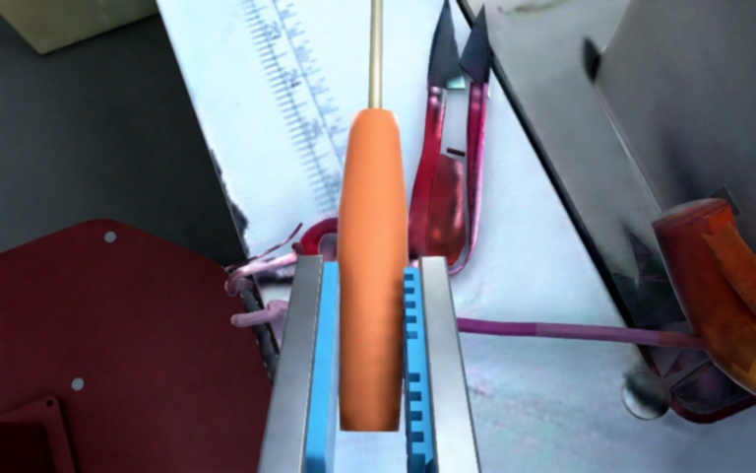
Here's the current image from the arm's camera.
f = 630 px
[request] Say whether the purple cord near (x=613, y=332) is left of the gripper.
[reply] No.
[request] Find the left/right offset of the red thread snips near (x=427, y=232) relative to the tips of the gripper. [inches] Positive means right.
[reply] 0.8
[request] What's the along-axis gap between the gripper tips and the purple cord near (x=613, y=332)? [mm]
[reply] 30
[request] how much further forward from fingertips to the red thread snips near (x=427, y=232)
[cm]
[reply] 8.3
